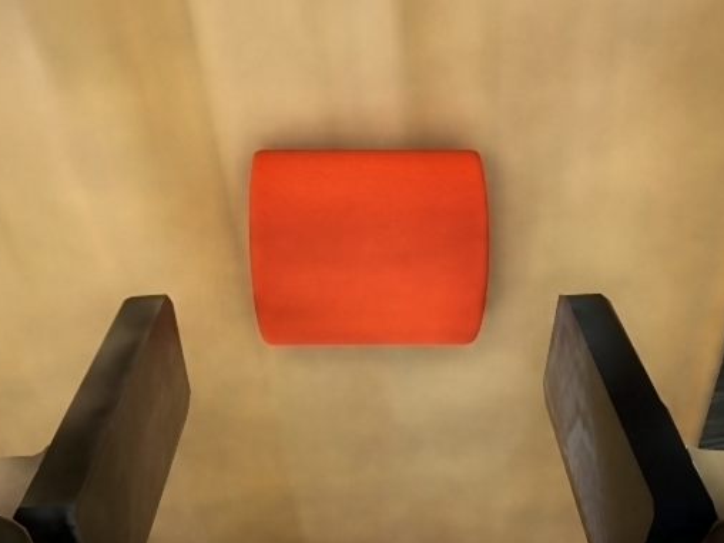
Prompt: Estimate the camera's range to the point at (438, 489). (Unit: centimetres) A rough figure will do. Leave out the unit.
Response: 17

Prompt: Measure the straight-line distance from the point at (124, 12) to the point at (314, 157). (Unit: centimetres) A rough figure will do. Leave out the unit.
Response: 4

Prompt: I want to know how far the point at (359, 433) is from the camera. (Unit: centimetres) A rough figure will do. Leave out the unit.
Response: 16

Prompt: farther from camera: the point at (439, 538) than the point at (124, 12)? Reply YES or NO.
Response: YES.

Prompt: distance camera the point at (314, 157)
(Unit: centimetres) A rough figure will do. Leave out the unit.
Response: 11

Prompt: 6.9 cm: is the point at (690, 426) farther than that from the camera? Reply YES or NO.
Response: YES.

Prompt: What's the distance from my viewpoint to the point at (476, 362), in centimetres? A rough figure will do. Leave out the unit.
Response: 14

